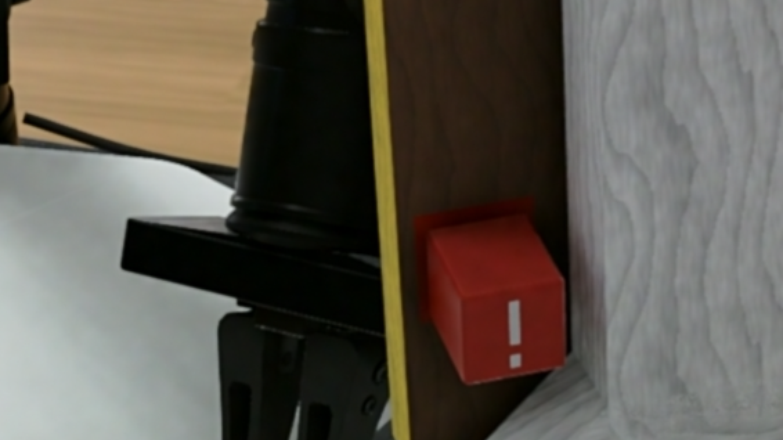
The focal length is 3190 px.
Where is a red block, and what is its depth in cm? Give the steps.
Pixel: (475, 303)
Endpoints: (483, 221), (510, 376)
Size in pixels = √((510 − 483)² + (376 − 221)²) = 157 px
Real size ≈ 3.4 cm
Depth = focal length × real size / size in pixels = 3190 × 3.4 / 157 = 69.1 cm
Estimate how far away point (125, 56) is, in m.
2.874
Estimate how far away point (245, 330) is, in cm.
89.9
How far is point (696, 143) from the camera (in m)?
0.637
